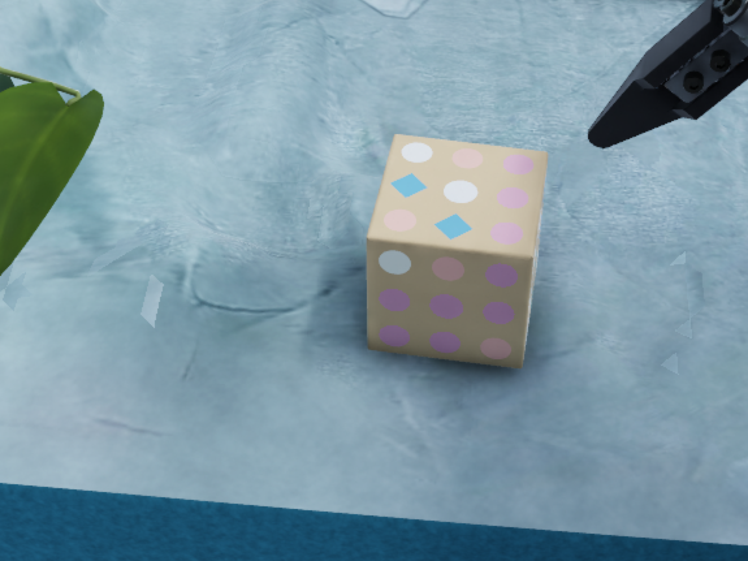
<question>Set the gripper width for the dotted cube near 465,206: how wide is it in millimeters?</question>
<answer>57mm</answer>
